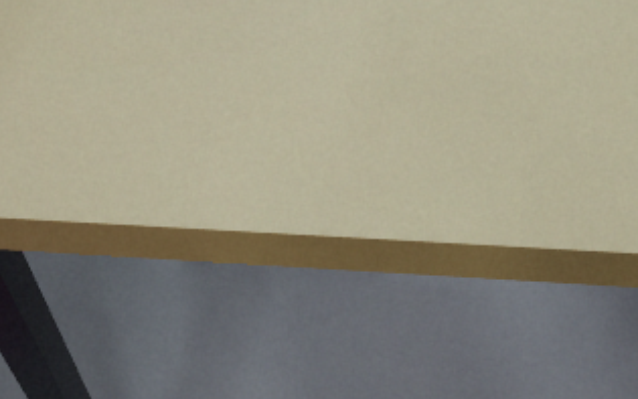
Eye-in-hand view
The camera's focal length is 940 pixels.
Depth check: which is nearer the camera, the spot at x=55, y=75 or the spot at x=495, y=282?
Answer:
The spot at x=55, y=75.
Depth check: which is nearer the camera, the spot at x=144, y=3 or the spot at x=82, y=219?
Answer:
The spot at x=82, y=219.
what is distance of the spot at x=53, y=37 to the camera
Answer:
0.440 m.
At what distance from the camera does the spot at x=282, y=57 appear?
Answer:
0.430 m.
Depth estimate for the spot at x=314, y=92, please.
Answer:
0.418 m.
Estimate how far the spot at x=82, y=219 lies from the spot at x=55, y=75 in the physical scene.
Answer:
0.085 m.
